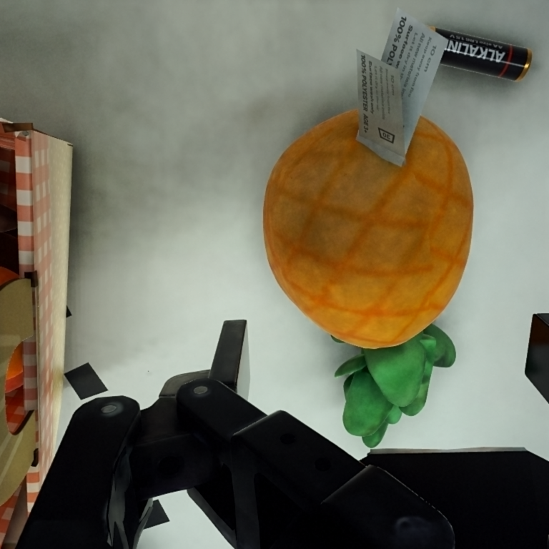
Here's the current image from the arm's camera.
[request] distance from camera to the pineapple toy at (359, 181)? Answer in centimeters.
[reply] 18.1 cm
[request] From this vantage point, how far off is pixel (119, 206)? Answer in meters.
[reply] 0.267 m
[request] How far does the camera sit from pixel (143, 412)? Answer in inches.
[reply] 4.6 in
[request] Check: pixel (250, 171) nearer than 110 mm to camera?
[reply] no
